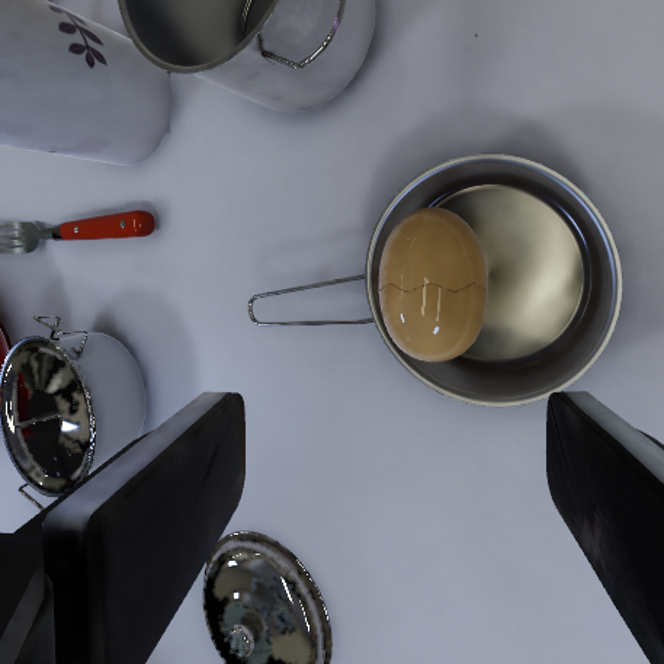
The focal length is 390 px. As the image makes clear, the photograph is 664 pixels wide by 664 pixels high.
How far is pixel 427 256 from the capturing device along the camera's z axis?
0.444 feet

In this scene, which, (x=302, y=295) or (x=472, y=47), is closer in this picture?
(x=472, y=47)

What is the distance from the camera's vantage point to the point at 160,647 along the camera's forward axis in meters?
0.353

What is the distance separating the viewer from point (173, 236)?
0.875 feet

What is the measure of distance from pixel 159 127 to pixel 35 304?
198 mm

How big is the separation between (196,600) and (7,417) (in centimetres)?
17.5

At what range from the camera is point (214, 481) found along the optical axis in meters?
0.075

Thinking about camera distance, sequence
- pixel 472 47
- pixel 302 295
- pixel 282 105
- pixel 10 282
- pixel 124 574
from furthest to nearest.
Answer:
pixel 10 282 → pixel 302 295 → pixel 282 105 → pixel 472 47 → pixel 124 574

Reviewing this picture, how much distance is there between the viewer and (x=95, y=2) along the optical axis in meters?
0.261

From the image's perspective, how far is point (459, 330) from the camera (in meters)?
0.140

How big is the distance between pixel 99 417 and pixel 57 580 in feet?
0.832

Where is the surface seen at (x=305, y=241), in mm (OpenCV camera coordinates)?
(-10, -54, 214)

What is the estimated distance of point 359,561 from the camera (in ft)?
0.795

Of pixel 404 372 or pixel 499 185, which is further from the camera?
pixel 404 372

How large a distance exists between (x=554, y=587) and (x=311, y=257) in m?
0.189

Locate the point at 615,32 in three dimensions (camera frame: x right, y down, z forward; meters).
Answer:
(0.113, -0.118, 0.114)

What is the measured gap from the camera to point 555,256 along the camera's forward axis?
148 millimetres
